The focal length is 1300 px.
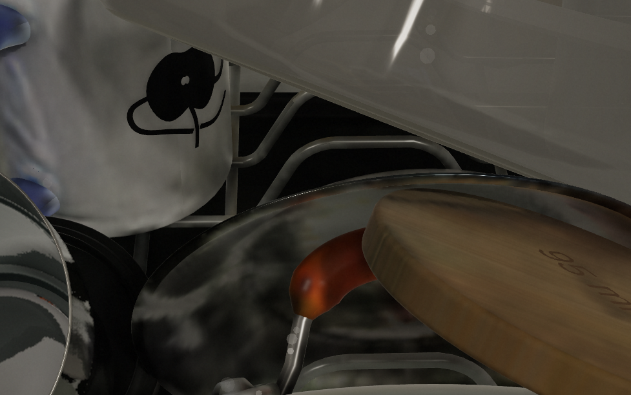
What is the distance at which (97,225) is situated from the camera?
40.9 centimetres

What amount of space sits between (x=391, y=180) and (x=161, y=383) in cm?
10.6

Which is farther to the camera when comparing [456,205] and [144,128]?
[144,128]

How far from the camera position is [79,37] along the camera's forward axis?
1.196ft

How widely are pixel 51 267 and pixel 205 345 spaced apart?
0.157 ft

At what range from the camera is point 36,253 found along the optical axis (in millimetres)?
306

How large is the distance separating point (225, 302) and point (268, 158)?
20.2 cm

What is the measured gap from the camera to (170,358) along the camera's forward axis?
0.333m

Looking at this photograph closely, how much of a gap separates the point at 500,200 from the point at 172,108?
122 millimetres

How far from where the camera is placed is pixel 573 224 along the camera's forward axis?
316 mm

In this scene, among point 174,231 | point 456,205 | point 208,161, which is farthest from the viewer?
point 174,231

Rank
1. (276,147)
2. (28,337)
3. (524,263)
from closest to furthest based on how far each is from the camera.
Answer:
(524,263) < (28,337) < (276,147)

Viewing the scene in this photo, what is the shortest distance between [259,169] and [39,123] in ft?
0.502

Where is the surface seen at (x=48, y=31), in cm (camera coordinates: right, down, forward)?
(-7.4, -4.6, 36.4)

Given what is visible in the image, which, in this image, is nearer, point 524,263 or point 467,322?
point 467,322

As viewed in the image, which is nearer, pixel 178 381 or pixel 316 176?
pixel 178 381

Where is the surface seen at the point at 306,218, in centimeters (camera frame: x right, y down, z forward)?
(-0.2, 0.5, 31.2)

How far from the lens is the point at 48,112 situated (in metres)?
0.383

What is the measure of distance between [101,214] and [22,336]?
79mm

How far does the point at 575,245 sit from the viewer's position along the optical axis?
286 mm

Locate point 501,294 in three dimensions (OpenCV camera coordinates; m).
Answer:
(0.033, 0.017, 0.232)

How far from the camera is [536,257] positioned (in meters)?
0.264

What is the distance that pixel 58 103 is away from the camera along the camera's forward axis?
380 mm
